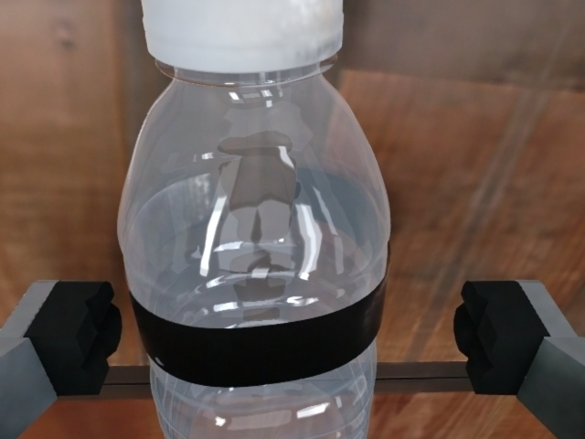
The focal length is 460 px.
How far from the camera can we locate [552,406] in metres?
0.09

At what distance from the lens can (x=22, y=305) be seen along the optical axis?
8.8cm

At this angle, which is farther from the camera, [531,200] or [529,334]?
[531,200]

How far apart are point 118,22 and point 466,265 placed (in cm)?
12.8

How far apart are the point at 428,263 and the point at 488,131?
1.95 inches

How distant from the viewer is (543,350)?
0.08 m

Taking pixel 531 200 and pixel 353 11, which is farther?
pixel 531 200

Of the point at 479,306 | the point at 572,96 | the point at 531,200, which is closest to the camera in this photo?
the point at 479,306

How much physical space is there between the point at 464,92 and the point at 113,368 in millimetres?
150

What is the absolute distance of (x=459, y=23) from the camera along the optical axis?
0.11 m

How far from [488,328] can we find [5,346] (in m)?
0.09

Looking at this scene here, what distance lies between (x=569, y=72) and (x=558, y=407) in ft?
0.28

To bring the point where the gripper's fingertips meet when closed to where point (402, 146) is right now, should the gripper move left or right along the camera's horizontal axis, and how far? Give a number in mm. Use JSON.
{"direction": "right", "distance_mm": 32}

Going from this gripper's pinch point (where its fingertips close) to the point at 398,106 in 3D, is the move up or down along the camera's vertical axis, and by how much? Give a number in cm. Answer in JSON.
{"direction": "up", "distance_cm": 4.7}

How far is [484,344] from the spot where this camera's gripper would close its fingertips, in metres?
0.04

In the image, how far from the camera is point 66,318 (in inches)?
3.38

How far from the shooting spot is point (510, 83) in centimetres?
11.9

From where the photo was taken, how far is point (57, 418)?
0.607 ft

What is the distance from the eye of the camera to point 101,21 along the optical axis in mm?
99

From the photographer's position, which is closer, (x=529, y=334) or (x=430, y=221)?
(x=529, y=334)

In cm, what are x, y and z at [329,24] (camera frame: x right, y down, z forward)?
(0.6, -3.0, 7.0)

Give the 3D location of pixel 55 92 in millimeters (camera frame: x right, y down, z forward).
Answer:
(-55, -30, 107)

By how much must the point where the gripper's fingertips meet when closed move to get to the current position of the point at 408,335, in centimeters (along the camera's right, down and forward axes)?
(4.6, 2.7, 7.5)

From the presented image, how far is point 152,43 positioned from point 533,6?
8.9cm

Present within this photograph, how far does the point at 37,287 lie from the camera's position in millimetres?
93

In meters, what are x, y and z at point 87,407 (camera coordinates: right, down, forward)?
(-0.082, 0.075, 0.183)

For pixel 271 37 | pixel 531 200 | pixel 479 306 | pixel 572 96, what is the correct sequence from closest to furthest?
pixel 271 37 → pixel 479 306 → pixel 572 96 → pixel 531 200
